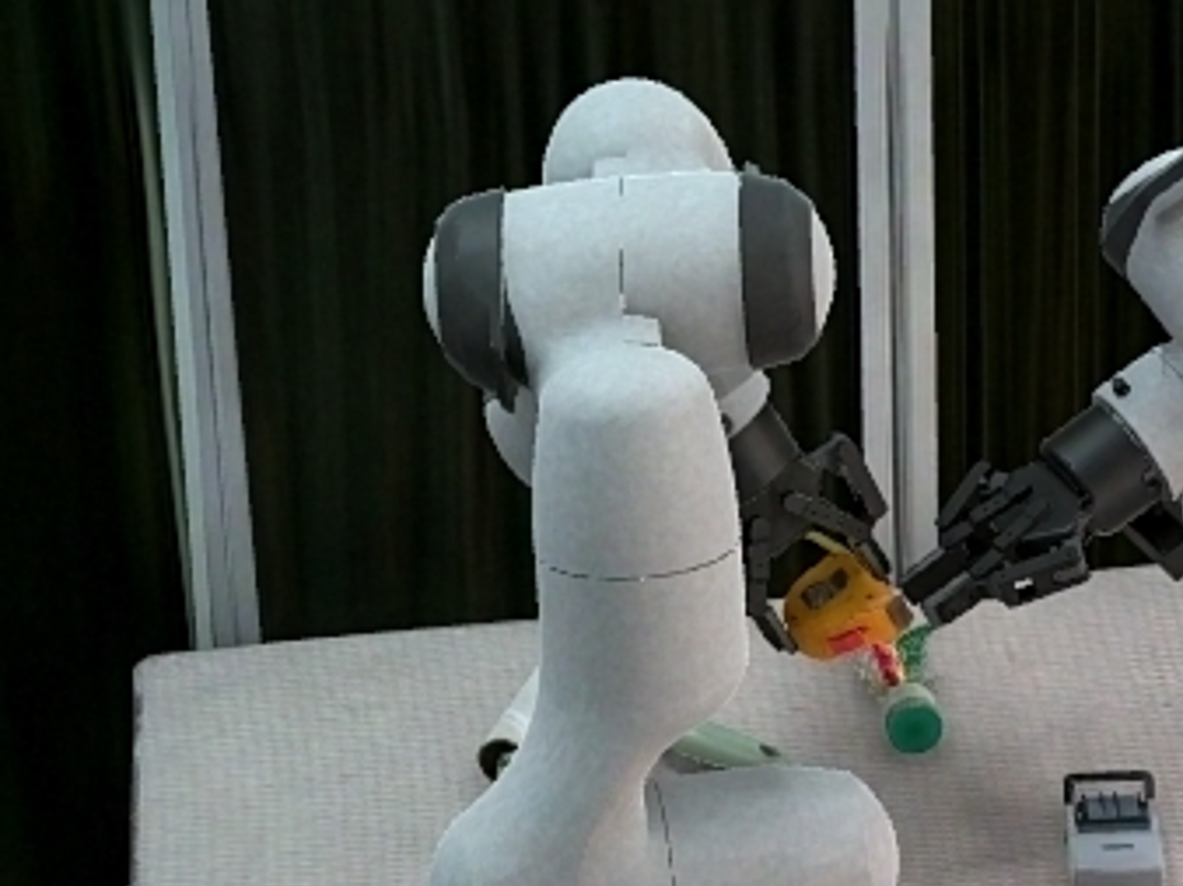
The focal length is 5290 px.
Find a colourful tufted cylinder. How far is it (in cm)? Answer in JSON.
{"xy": [925, 723], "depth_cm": 356.6}
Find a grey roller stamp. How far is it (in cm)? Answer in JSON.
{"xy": [1121, 845], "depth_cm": 344.1}
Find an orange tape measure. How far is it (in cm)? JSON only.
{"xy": [845, 621], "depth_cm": 341.4}
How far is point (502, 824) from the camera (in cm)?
284.0
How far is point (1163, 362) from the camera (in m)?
3.412
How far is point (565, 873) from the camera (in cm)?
282.8
